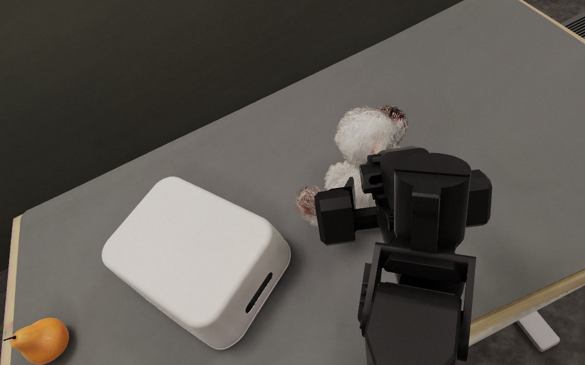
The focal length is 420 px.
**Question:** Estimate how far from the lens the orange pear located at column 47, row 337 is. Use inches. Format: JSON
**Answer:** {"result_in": 26.8}

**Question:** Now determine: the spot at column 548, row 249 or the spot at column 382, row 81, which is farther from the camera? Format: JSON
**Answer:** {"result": "spot at column 382, row 81"}

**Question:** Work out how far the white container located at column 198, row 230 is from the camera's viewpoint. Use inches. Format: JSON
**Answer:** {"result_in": 26.4}

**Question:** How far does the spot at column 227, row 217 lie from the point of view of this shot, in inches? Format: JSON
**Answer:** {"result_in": 26.4}

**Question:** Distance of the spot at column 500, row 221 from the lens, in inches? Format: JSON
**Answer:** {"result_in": 25.1}

